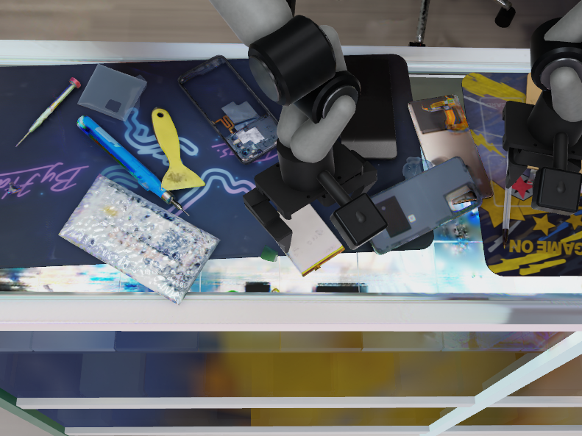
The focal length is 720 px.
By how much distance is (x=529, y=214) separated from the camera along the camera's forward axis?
923mm

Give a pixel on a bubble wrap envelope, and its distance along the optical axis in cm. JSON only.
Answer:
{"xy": [161, 237], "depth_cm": 87.4}

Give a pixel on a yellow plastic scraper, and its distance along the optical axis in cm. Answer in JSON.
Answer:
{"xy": [174, 173], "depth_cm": 90.8}

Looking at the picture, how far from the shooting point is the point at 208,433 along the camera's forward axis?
171.1 cm

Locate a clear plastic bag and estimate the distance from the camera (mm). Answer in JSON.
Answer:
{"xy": [106, 90], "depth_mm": 959}

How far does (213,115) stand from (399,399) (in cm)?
71.1

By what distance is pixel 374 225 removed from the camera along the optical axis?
70.6cm

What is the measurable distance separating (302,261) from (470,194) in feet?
0.78

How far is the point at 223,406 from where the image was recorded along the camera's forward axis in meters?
1.38

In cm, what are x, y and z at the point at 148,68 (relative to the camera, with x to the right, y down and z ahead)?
(-19.6, -20.6, 98.6)

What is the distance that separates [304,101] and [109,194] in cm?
33.3

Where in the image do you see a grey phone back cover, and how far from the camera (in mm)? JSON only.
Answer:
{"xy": [424, 209], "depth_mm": 907}

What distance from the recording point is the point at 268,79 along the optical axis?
0.63 metres

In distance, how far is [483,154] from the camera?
37.65 inches

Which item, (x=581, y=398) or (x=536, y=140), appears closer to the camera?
(x=536, y=140)

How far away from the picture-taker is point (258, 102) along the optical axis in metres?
0.97

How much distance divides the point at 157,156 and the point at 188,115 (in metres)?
0.07

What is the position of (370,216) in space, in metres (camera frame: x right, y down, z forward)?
(0.078, -0.001, 0.707)

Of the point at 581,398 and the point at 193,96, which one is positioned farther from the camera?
the point at 581,398

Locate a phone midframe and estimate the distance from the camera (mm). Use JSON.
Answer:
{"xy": [253, 140], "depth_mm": 942}

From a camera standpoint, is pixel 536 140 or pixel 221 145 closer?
pixel 536 140

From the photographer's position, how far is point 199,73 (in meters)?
0.98
